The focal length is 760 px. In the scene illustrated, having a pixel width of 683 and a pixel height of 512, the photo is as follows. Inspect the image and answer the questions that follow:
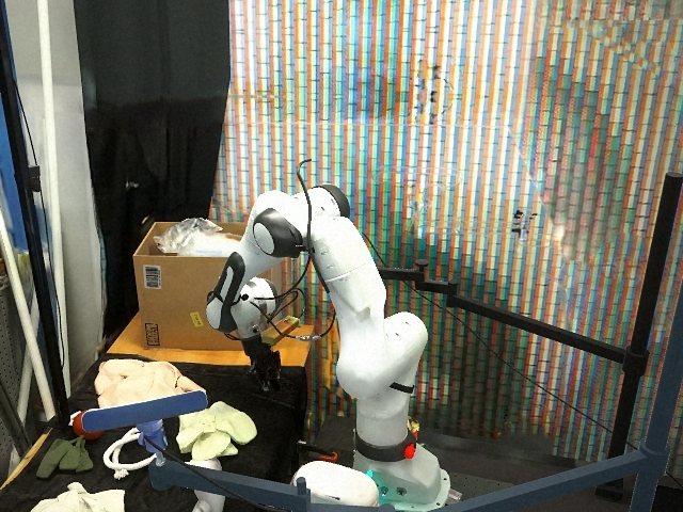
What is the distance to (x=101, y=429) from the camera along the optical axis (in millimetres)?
1065

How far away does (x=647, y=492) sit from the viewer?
126.5 centimetres

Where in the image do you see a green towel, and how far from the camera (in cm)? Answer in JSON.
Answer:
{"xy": [218, 424], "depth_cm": 189.3}

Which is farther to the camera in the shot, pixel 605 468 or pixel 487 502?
pixel 605 468

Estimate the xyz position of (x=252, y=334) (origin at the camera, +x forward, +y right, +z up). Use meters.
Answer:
(1.960, -0.230, -0.203)

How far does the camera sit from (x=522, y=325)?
176.0 cm

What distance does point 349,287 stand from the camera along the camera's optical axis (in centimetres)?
149.0

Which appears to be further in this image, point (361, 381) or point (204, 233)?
point (204, 233)

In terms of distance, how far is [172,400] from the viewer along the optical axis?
3.598 ft

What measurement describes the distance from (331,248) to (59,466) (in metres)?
0.870

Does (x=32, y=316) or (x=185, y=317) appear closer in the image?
(x=185, y=317)

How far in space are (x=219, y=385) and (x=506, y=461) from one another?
802 mm

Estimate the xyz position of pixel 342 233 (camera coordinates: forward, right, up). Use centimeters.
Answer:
(148.7, 0.1, 4.5)

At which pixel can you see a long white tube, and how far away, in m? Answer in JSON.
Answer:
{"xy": [48, 405], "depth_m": 2.657}

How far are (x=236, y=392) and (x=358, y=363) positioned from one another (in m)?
0.736

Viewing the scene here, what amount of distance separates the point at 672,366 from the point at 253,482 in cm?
65.8

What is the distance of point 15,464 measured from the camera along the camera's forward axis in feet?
8.934

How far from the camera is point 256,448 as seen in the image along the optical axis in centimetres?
187.9

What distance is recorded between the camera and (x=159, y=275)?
2190mm
